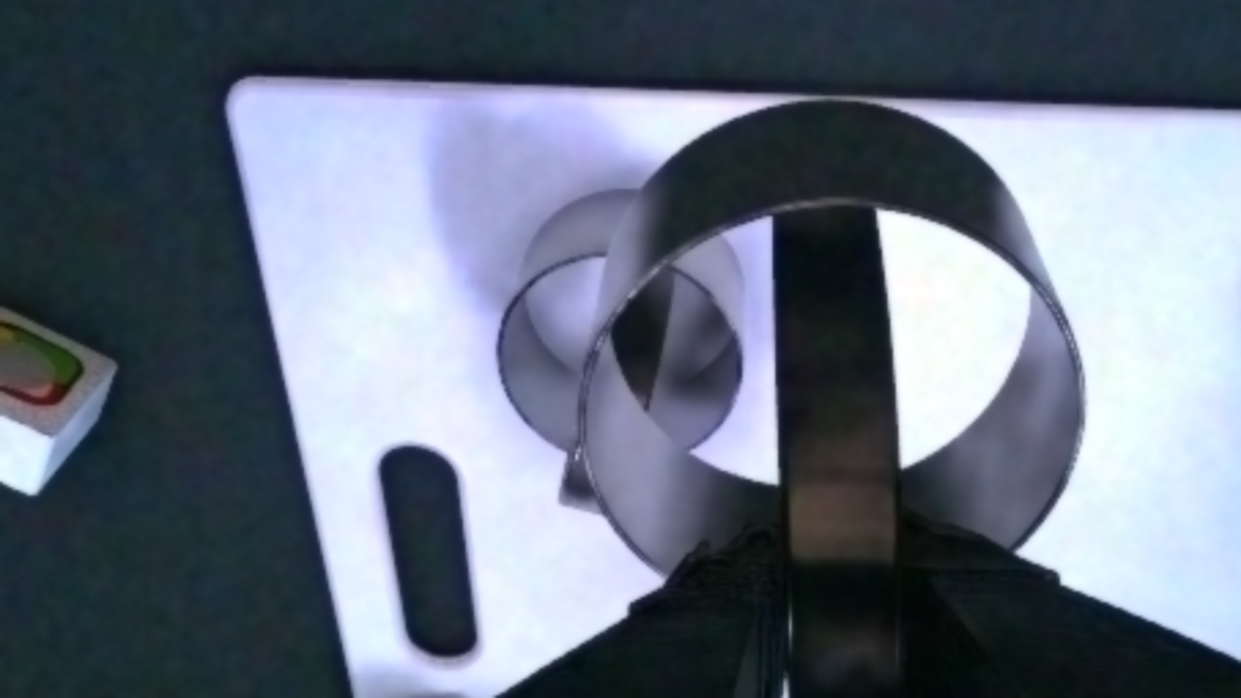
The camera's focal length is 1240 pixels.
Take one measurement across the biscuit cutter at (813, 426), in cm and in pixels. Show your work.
Real size ≈ 6.8 cm
Edge pixels: (644, 563), (1037, 246)
Size in the image = √((1037 - 644)² + (563 - 246)²) = 505 px
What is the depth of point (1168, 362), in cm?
30.8
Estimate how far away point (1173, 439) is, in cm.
32.2
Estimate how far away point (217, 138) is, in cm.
29.0
